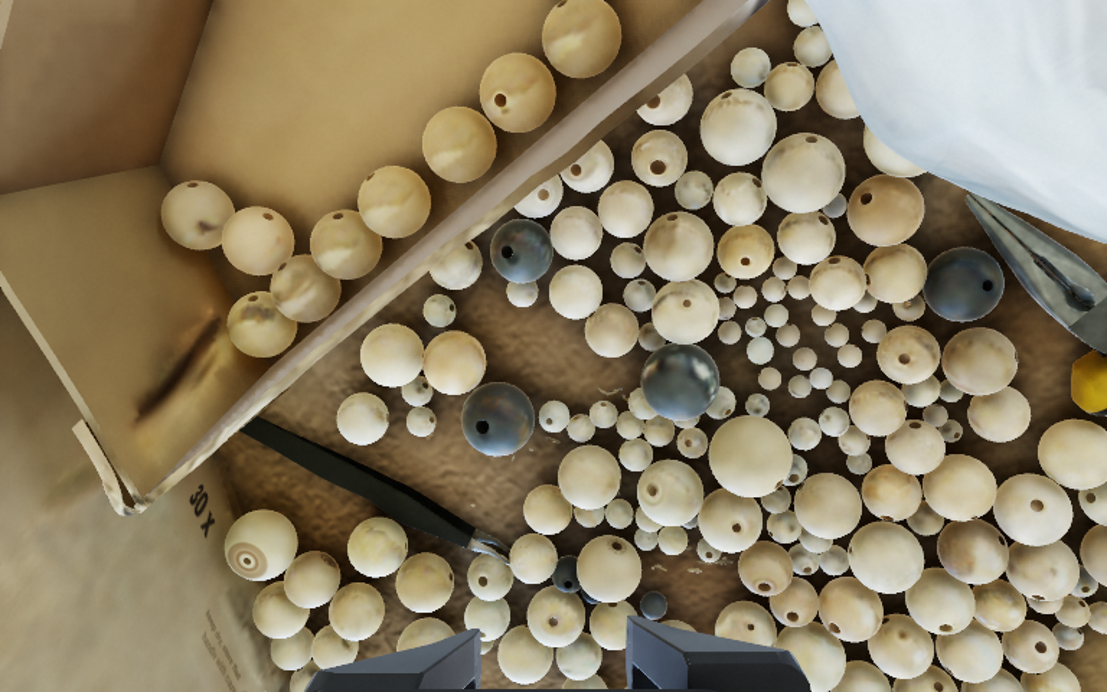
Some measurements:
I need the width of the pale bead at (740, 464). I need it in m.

0.029m

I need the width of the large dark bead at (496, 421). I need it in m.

0.027m

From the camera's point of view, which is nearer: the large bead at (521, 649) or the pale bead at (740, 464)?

the pale bead

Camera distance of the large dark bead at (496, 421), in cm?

30.0cm

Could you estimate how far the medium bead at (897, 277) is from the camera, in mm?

269mm

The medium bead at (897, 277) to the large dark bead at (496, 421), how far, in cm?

14.6cm

